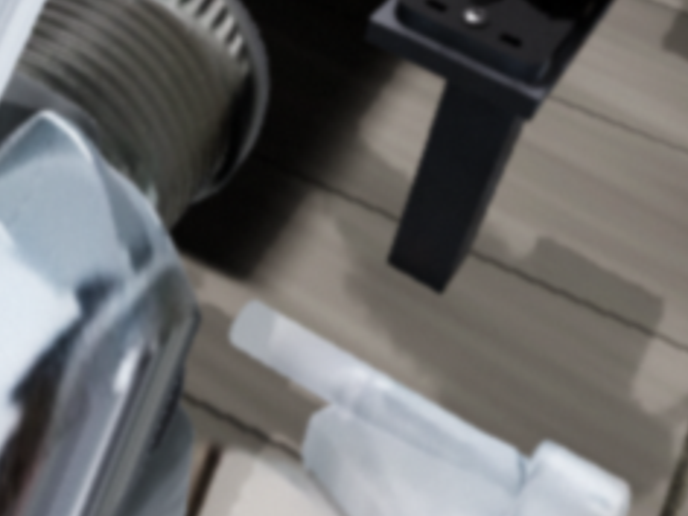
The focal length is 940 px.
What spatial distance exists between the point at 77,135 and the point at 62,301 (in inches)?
2.05

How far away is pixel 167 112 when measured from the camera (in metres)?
0.384

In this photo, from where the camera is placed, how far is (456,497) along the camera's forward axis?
492mm

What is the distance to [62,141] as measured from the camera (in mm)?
268

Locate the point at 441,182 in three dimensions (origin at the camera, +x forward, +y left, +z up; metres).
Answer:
(0.559, -0.057, 0.046)

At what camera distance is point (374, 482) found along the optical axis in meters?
0.500

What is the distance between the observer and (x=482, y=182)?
1.780ft

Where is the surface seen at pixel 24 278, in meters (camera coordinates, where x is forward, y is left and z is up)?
(0.243, 0.084, -0.005)

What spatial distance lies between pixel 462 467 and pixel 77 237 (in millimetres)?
291

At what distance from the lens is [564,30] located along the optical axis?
398 millimetres

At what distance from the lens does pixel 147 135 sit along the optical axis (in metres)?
0.374

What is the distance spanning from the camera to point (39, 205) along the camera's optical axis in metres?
0.255

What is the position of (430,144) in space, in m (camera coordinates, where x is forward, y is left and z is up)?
(0.544, -0.050, 0.066)

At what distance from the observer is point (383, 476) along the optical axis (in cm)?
50.0
